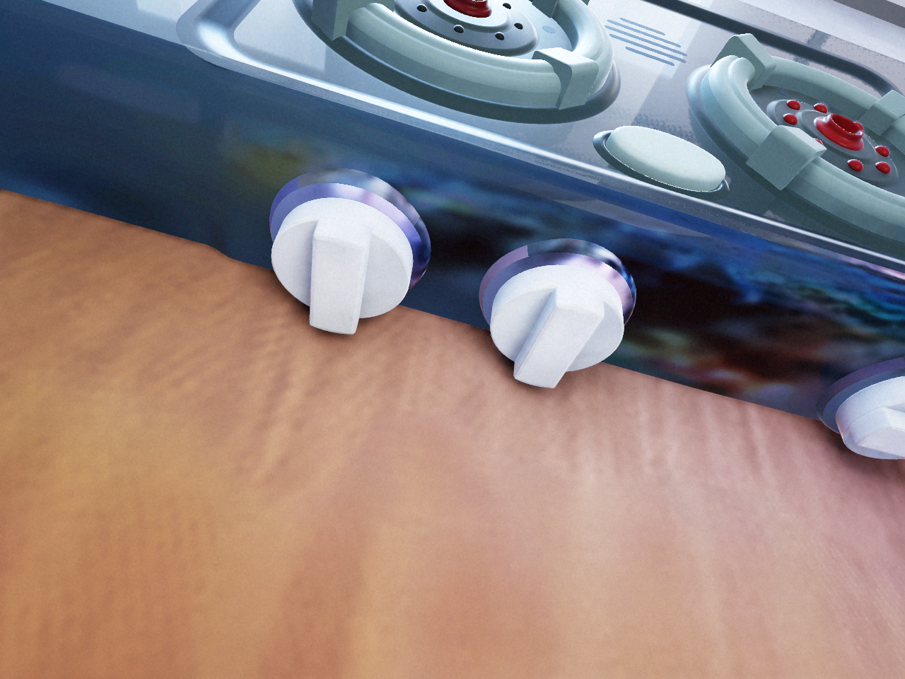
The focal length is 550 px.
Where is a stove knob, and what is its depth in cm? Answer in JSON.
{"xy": [348, 259], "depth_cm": 10.3}
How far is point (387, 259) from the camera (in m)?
0.110
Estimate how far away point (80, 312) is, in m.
0.112
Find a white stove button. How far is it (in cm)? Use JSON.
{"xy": [662, 163], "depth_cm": 12.1}
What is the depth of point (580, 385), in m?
0.135
